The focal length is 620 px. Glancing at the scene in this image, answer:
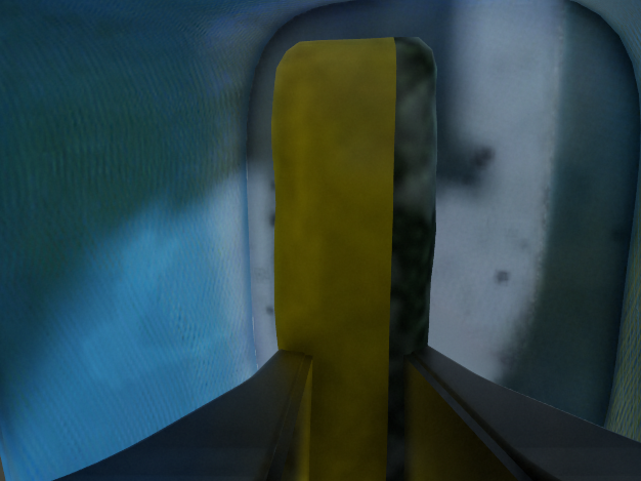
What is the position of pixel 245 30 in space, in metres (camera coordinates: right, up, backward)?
(-0.019, 0.054, -0.158)

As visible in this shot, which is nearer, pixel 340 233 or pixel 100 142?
pixel 340 233

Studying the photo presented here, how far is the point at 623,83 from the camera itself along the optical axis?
0.14 m

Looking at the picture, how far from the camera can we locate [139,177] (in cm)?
14.9

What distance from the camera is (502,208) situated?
0.515 ft

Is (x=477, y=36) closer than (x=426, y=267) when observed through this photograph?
No

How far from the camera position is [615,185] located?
14.5 cm

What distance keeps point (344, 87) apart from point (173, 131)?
0.287 feet

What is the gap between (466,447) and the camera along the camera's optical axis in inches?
2.18

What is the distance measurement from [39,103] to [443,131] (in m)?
0.09

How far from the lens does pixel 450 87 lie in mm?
154

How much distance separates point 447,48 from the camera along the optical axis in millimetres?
152

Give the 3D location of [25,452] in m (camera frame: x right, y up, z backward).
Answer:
(-0.063, -0.046, -0.132)

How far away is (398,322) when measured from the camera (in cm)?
8.4

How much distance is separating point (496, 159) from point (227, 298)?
0.283 ft

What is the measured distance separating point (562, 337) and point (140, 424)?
0.366 ft
